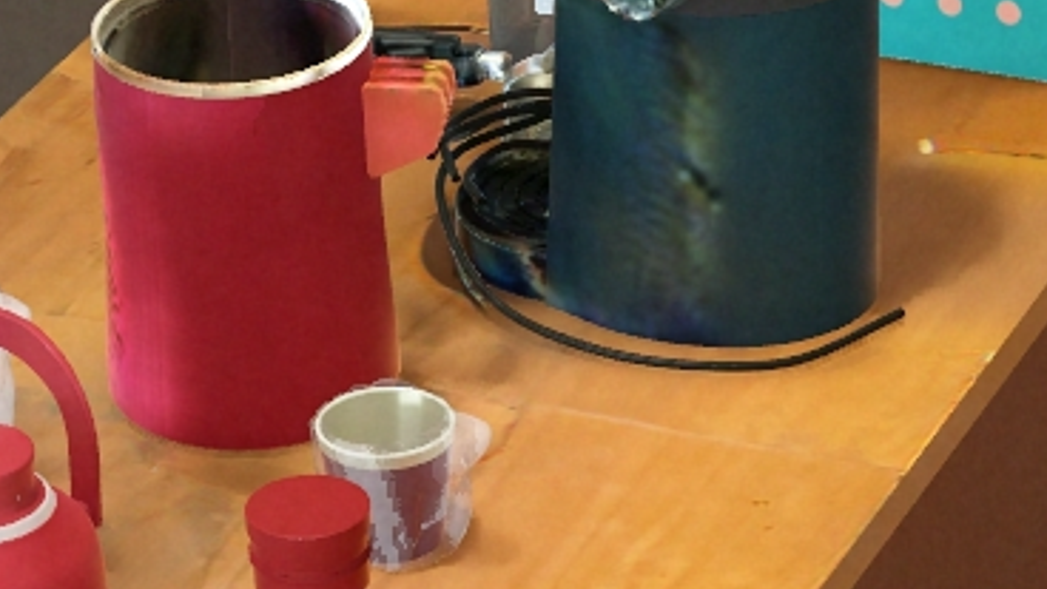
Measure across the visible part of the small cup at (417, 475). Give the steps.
True span ~ 8.7 cm
Edges: (365, 384), (457, 544)
Apparent span = sqrt((457 - 365)**2 + (544 - 384)**2) = 185 px
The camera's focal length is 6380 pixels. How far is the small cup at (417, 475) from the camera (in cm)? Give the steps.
Distance from the camera = focal length * true span / apparent span = 6380 * 8.7 / 185 = 300.0 cm
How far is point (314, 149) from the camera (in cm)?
295.8
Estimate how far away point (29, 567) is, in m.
2.83
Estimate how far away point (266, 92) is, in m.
2.94
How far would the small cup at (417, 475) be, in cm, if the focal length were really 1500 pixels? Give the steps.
Distance from the camera = focal length * true span / apparent span = 1500 * 8.7 / 185 = 70.5 cm
